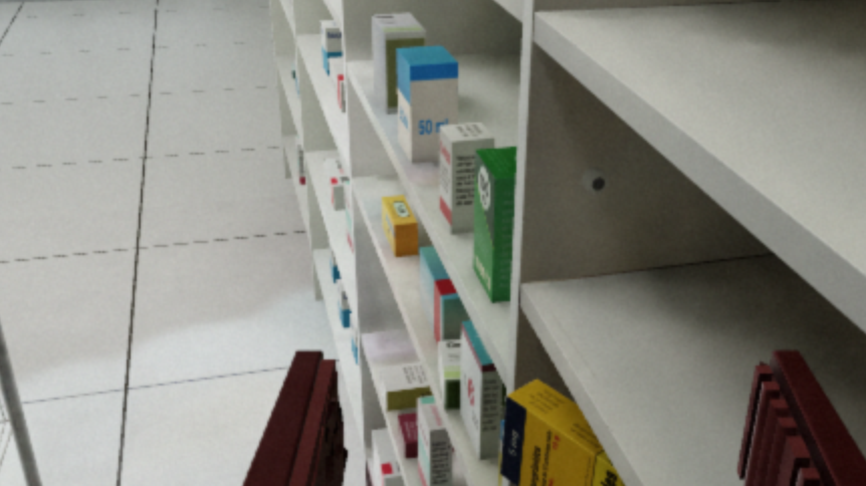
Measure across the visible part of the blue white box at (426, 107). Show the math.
True span ≈ 9.9 cm
Endpoints: (426, 46), (426, 162)
Apparent span = 162 - 46 = 116 px
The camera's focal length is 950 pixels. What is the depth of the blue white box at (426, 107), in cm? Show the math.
Depth = focal length * true span / apparent span = 950 * 9.9 / 116 = 81.1 cm
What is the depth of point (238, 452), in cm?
153.1
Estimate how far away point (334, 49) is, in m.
1.463
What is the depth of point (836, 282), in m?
0.228
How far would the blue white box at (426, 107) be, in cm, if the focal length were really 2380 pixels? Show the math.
Depth = focal length * true span / apparent span = 2380 * 9.9 / 116 = 203.1 cm
